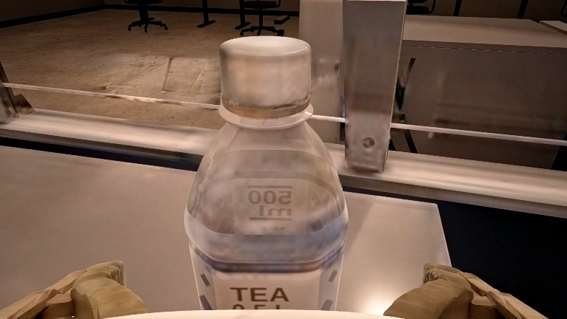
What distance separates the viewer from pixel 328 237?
0.12m

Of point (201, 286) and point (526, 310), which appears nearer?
point (526, 310)

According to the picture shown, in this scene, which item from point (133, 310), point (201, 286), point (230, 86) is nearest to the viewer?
point (133, 310)

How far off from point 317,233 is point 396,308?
50 millimetres

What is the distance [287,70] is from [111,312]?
74 mm

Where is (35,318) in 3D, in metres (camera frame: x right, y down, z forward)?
(-0.061, 0.039, 0.087)

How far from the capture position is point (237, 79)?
0.342 ft

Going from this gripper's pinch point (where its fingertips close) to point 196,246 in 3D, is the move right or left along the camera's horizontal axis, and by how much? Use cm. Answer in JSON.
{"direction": "left", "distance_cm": 2.8}

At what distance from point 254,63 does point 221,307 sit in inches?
3.49

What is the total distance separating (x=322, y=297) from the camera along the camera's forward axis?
0.433ft

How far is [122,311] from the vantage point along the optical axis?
6.5cm

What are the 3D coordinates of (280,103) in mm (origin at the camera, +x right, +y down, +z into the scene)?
(-1, -17, 106)

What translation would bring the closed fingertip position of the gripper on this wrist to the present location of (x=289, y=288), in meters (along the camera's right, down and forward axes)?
(0.005, -0.008, -0.022)

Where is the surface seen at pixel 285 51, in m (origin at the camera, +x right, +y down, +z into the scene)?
(0.001, -0.032, 0.103)

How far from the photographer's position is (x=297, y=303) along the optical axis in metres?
0.13

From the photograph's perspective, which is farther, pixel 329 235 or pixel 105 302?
pixel 329 235

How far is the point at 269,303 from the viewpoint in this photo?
12.8 centimetres

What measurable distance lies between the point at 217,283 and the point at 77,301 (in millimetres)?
47

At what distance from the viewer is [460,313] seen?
0.268ft

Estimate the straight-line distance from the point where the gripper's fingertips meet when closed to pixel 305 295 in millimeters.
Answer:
23

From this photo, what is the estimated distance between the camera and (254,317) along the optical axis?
0.084ft

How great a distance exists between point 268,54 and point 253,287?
0.08 m

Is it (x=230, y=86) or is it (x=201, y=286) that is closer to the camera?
(x=230, y=86)

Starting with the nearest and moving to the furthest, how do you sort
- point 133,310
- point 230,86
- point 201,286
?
point 133,310
point 230,86
point 201,286

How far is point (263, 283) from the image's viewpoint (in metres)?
0.12
